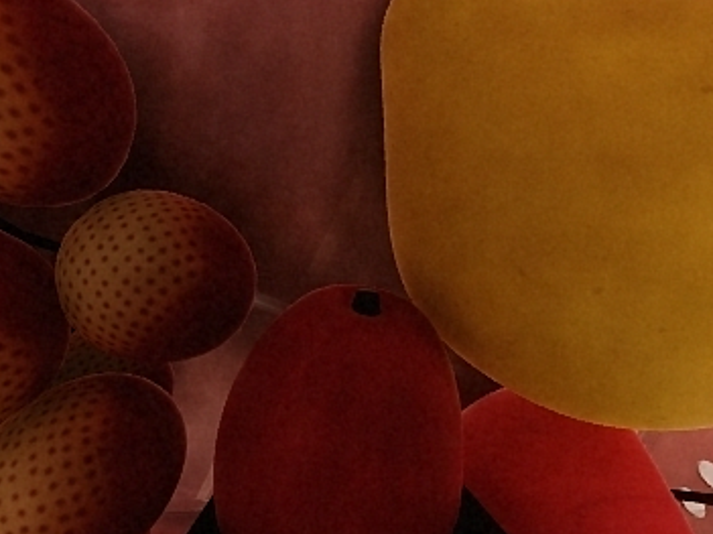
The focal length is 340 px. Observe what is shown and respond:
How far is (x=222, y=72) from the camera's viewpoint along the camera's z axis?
0.075 metres

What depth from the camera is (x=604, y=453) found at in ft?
0.260

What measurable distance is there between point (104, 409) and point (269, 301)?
5.0 centimetres

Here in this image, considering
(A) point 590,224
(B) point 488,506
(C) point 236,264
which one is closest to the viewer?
(A) point 590,224

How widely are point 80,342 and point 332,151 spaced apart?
8.1cm

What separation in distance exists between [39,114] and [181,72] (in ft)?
0.116

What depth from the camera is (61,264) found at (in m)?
0.051

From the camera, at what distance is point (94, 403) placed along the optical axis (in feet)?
0.179

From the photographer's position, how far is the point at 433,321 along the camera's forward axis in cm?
5.9

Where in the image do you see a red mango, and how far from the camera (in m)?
[372, 384], 0.045 m

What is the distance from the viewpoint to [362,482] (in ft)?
0.145

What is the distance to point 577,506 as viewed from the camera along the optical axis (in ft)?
0.241

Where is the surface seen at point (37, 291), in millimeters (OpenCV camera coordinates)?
(-53, 4, 51)

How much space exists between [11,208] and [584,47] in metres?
0.120

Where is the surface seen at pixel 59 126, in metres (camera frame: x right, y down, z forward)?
(-0.045, -0.021, 0.048)

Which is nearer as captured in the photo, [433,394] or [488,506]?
[433,394]

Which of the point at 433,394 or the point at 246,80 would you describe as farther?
the point at 246,80

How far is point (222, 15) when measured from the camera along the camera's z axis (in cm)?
7.1
